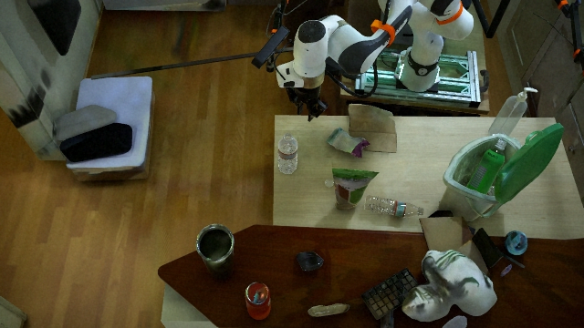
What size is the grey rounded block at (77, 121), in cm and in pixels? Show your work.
Physical size: about 29.0 cm
Endpoints: (57, 129), (112, 110)
Size in pixels = sqrt((112 - 57)^2 + (129 - 110)^2) = 58 px
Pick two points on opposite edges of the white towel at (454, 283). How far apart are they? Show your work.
Physical size: about 21.3 cm
Endpoints: (412, 288), (489, 279)
Size in pixels = sqrt((489 - 412)^2 + (288 - 279)^2) = 78 px
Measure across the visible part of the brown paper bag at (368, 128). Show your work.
Physical size: about 16.9 cm
Endpoints: (349, 128), (395, 128)
Size in pixels = 395 - 349 = 46 px
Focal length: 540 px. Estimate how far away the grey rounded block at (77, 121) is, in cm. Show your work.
Depth = focal length * physical size / size in pixels = 540 * 29.0 / 58 = 270.0 cm
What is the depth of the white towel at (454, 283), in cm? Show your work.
Depth = focal length * physical size / size in pixels = 540 * 21.3 / 78 = 147.5 cm
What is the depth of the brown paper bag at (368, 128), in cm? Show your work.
Depth = focal length * physical size / size in pixels = 540 * 16.9 / 46 = 198.4 cm
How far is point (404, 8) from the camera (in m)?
1.424
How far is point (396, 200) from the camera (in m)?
1.765
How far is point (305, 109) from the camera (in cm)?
311.8
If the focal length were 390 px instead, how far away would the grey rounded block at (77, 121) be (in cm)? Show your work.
Depth = focal length * physical size / size in pixels = 390 * 29.0 / 58 = 195.0 cm
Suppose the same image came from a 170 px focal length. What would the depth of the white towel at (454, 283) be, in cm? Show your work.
Depth = focal length * physical size / size in pixels = 170 * 21.3 / 78 = 46.4 cm
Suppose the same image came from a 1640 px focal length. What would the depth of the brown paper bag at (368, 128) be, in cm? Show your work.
Depth = focal length * physical size / size in pixels = 1640 * 16.9 / 46 = 602.5 cm
